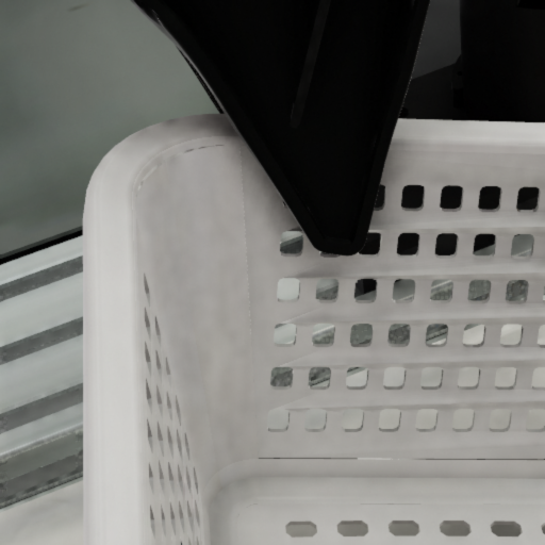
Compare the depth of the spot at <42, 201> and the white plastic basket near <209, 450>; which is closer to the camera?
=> The white plastic basket near <209, 450>
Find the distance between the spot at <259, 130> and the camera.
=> 16.3in
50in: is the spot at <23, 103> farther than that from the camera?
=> No
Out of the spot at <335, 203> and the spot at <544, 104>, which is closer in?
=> The spot at <335, 203>
